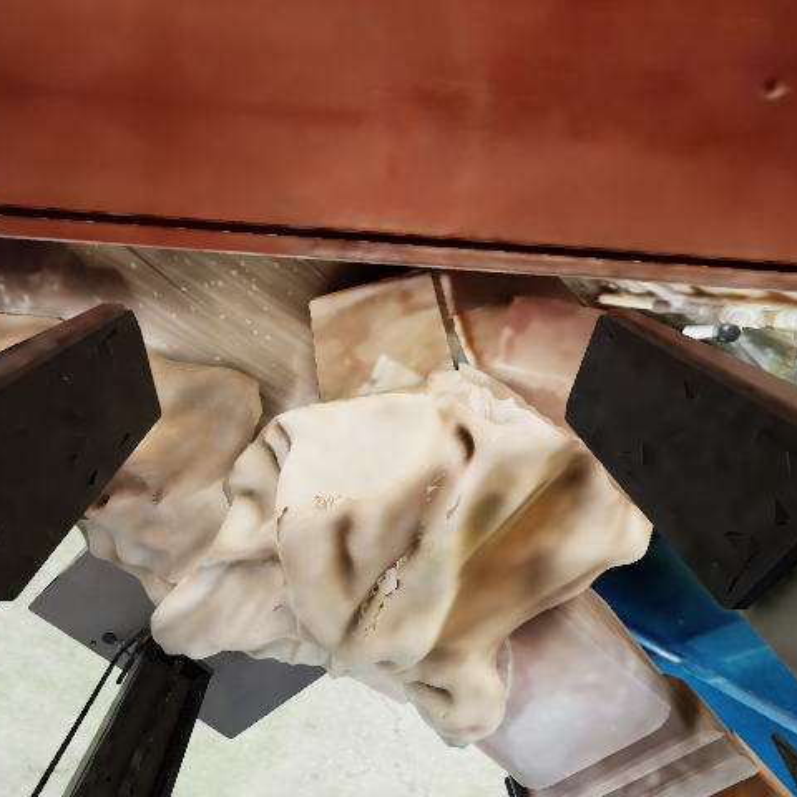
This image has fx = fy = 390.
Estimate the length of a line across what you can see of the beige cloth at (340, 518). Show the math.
True size ≈ 13.7 cm
Opposite edges: (251, 443), (498, 651)
Size in the image = √((498 - 251)² + (651 - 443)²) = 323 px
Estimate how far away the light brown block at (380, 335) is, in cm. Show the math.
True size ≈ 6.1 cm
Opposite edges: (315, 352), (441, 321)
Size in the image = √((441 - 315)² + (352 - 321)²) = 130 px
Depth = focal length · true size / size in the image = 390 · 6.1 / 130 = 18.3 cm
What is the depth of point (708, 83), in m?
0.138
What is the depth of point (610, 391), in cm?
6.9
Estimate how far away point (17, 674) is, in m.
1.258
